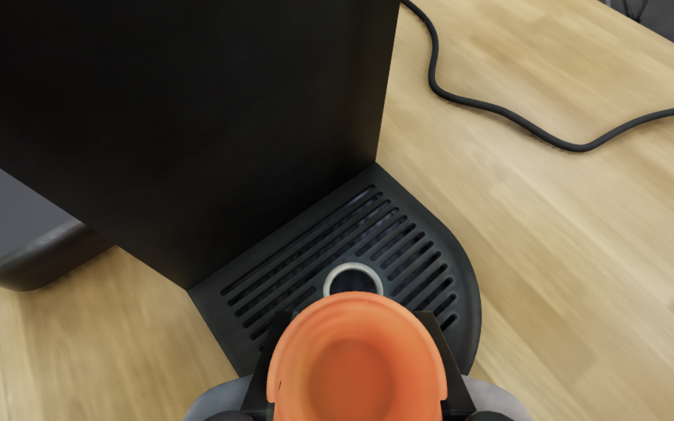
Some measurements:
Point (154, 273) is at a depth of 18.6 cm.
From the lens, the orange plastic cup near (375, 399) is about 10.5 cm away.
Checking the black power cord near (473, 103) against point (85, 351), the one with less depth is point (85, 351).
